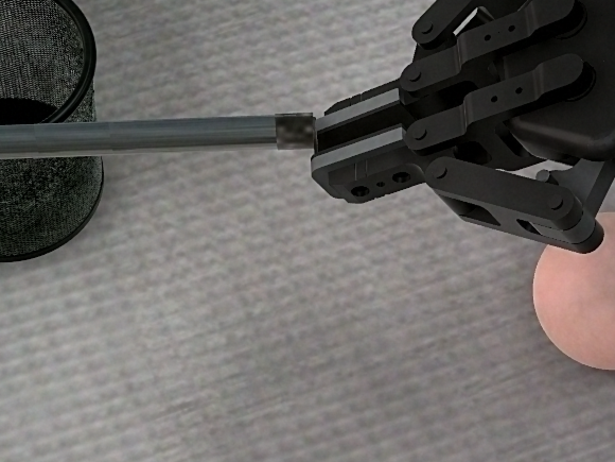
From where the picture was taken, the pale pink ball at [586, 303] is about 94.0 cm away.
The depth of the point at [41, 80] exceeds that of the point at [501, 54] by 20.5 cm.
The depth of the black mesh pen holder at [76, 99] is 93.9 cm.
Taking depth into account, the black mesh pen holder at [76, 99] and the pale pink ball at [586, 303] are 20.9 cm apart.
